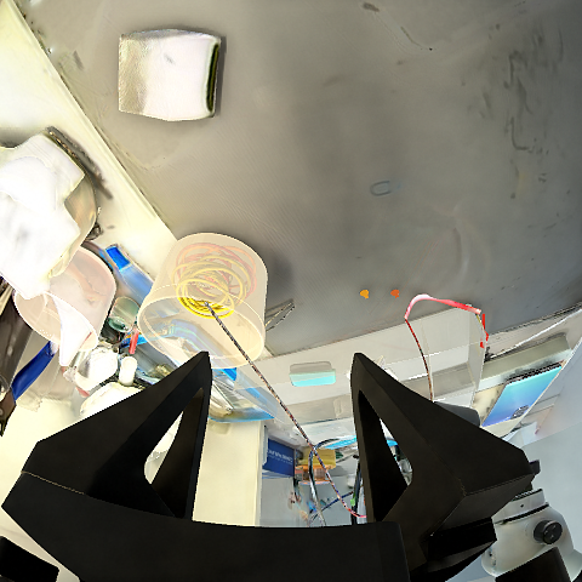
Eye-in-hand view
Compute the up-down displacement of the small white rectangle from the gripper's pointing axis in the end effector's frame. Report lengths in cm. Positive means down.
-11.0

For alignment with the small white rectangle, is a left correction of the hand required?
Yes.

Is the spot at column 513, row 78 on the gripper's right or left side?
right

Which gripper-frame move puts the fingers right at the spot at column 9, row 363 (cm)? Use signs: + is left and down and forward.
18.1, 2.7, 1.1

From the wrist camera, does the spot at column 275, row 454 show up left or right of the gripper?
left

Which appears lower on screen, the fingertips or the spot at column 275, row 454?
The spot at column 275, row 454.

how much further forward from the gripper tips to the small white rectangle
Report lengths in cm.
3.2

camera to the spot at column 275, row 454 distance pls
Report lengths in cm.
45.6

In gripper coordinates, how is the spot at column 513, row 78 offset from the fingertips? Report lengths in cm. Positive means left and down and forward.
-10.4, -12.4, 3.3

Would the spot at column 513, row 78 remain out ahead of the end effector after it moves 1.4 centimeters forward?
Yes.

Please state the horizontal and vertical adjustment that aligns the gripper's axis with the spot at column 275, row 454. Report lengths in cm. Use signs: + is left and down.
1.6, 37.1

